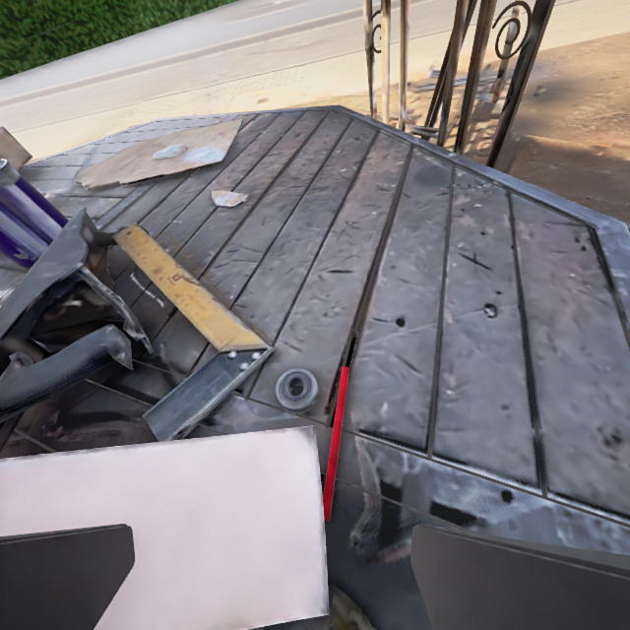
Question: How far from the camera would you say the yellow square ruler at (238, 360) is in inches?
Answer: 10.5 inches.

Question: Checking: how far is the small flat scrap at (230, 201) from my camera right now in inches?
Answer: 18.6 inches.

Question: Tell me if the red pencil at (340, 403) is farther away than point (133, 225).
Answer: No.

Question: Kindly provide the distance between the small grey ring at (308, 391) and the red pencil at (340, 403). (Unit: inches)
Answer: 1.2 inches.

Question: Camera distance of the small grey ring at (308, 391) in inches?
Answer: 9.4 inches.

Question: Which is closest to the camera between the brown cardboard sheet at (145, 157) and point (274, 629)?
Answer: Point (274, 629).

